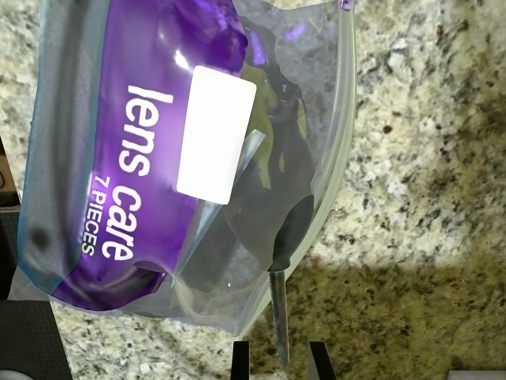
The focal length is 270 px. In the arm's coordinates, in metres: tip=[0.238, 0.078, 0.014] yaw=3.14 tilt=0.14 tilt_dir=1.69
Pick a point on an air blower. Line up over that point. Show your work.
Air blower: pixel (282, 246)
Where the gripper would land: (267, 274)
Error right in the image: about 0.003 m
Error up in the image: about 0.049 m
Image right, in the arm's axes = (cos(yaw), sin(yaw)) = (cos(3.14), sin(3.14)) = (-1.000, 0.002)
Image up, in the arm's axes = (-sin(yaw), cos(yaw)) = (-0.002, -1.000)
Move = error right * image right + error up * image up = 0.003 * (-1.000, 0.002) + 0.049 * (-0.002, -1.000) = (-0.003, -0.049) m
New position = tip + move = (0.238, 0.078) + (-0.003, -0.049) = (0.235, 0.029) m
Distance to move = sqrt((-0.003)^2 + (-0.049)^2) = 0.049 m
Lined up before the move (within 0.02 m)? 0.049 >= 0.02, so no
